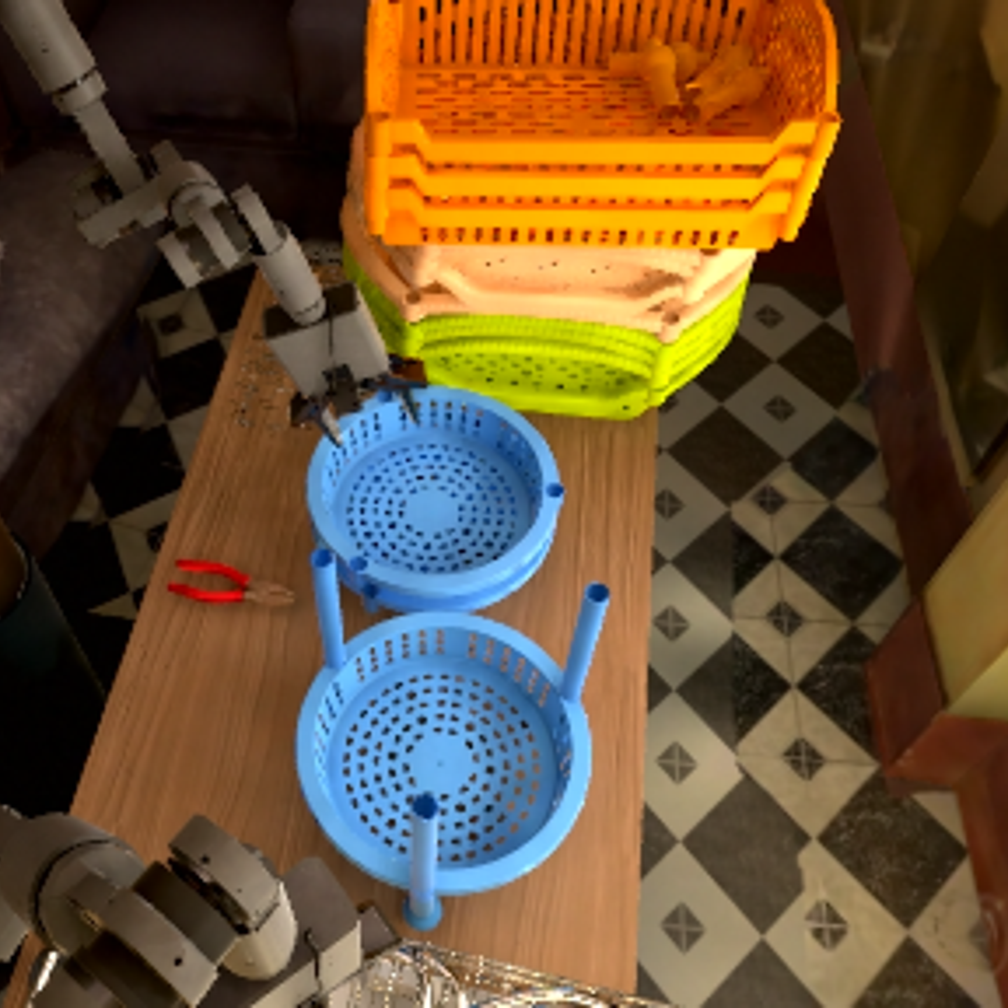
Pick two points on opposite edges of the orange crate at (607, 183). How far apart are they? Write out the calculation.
True span ≈ 44.0 cm
Edges: (364, 176), (818, 180)
Apparent span = √((818 − 364)² + (180 − 176)²) = 454 px
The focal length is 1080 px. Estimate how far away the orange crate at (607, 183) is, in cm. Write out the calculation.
Depth = focal length × true span ÷ apparent span = 1080 × 44.0 ÷ 454 = 104.7 cm
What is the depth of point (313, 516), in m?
1.224
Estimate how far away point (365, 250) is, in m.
1.314
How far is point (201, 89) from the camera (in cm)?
242.7
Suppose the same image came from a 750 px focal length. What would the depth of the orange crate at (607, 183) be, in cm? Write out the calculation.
Depth = focal length × true span ÷ apparent span = 750 × 44.0 ÷ 454 = 72.7 cm
